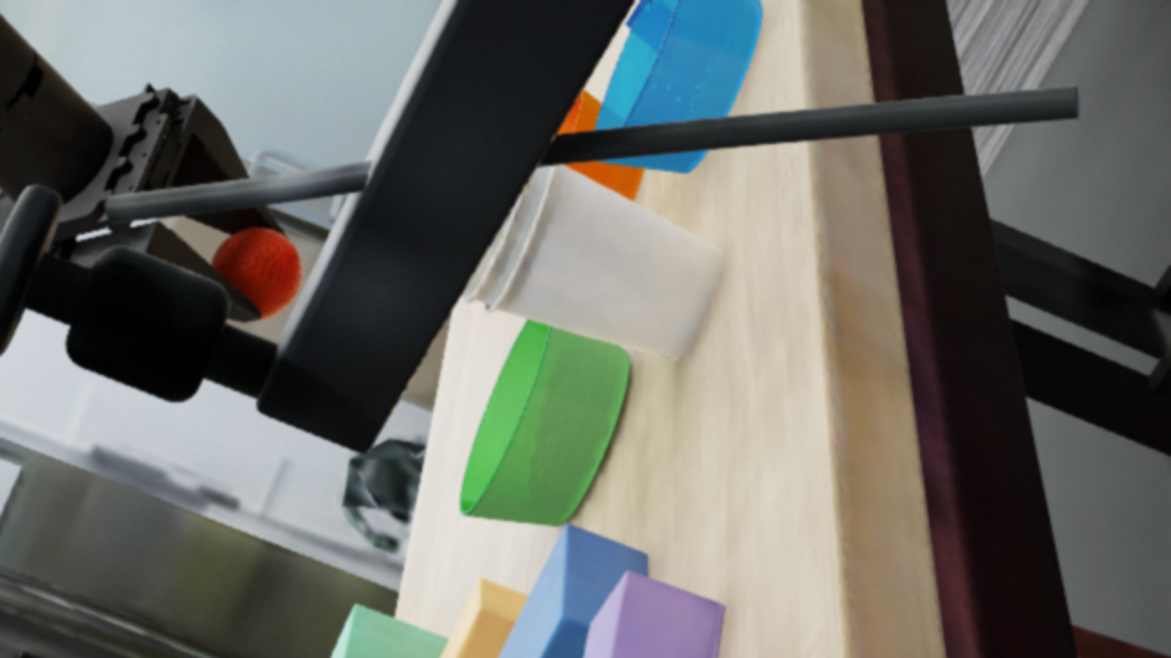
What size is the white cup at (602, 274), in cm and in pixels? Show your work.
Actual size ≈ 8.9 cm
Edges: (527, 239), (702, 322)
Size in pixels = √((702 - 527)² + (322 - 239)²) = 194 px
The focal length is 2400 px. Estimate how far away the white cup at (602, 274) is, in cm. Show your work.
Depth = focal length · actual size / size in pixels = 2400 · 8.9 / 194 = 110.1 cm
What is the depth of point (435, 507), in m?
1.662
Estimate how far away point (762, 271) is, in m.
1.010
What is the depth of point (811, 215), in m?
0.969
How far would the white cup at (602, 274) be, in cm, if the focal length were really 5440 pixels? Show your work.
Depth = focal length · actual size / size in pixels = 5440 · 8.9 / 194 = 249.6 cm
